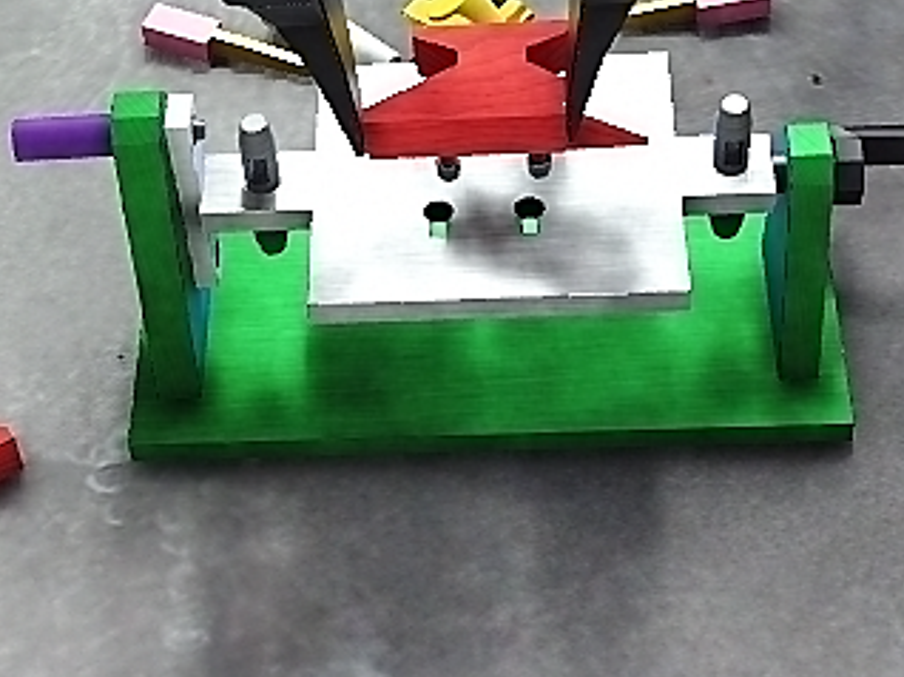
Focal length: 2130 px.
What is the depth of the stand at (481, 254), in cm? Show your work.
Physical span ≈ 23.3 cm
Opposite edges: (134, 265), (829, 245)
Apparent span = sqrt((829 - 134)^2 + (265 - 245)^2) = 695 px
Depth = focal length * physical span / apparent span = 2130 * 23.3 / 695 = 71.4 cm
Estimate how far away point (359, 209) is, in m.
0.707
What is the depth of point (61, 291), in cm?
81.1
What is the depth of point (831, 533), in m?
0.717
